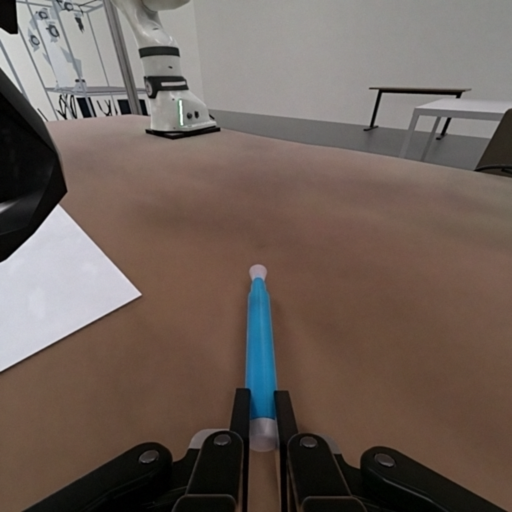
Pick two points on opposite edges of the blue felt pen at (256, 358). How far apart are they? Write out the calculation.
Physical size ≈ 1.4 cm
Edges: (246, 358), (274, 358)
Size in the image = 274 - 246 = 28 px
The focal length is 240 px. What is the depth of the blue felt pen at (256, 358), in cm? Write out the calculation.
Depth = focal length · physical size / size in the image = 240 · 1.4 / 28 = 12.0 cm
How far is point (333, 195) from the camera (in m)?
0.398
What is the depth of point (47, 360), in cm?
16.7
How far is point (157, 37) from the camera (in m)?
0.647
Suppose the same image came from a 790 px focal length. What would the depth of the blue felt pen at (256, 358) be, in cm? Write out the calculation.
Depth = focal length · physical size / size in the image = 790 · 1.4 / 28 = 39.5 cm
